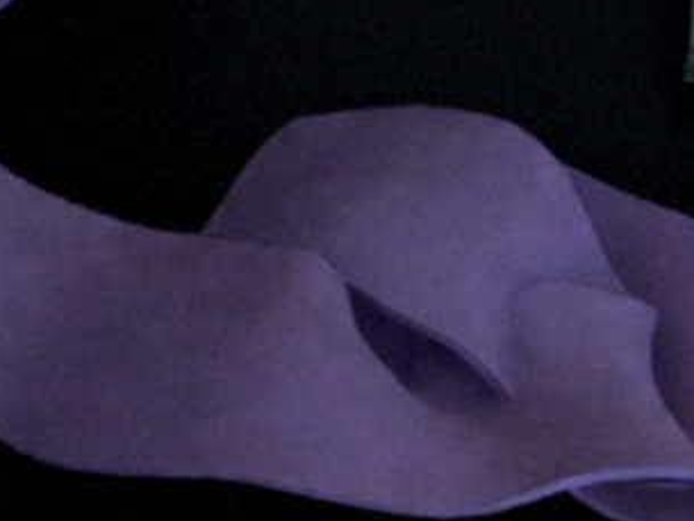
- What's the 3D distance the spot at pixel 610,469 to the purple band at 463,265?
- approximately 4.5 cm
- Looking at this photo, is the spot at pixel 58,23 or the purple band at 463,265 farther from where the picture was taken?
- the spot at pixel 58,23
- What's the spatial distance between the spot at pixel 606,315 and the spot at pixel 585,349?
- approximately 0.8 cm
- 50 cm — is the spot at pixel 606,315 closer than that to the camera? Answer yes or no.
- yes
